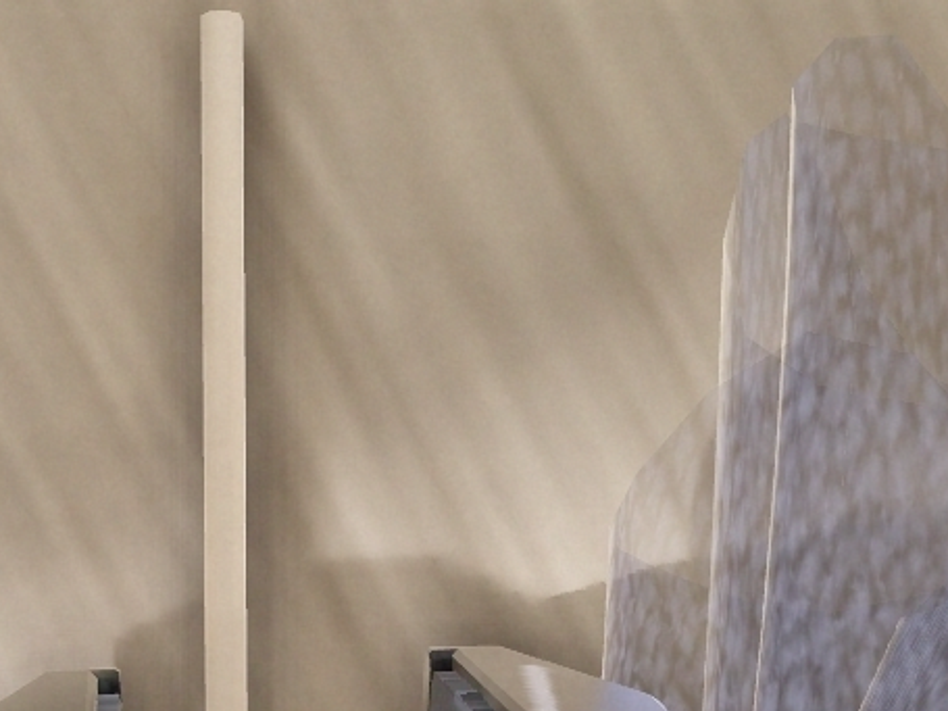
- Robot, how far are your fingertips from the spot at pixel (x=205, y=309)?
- 2.5 cm
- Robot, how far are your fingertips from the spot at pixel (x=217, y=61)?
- 3.9 cm
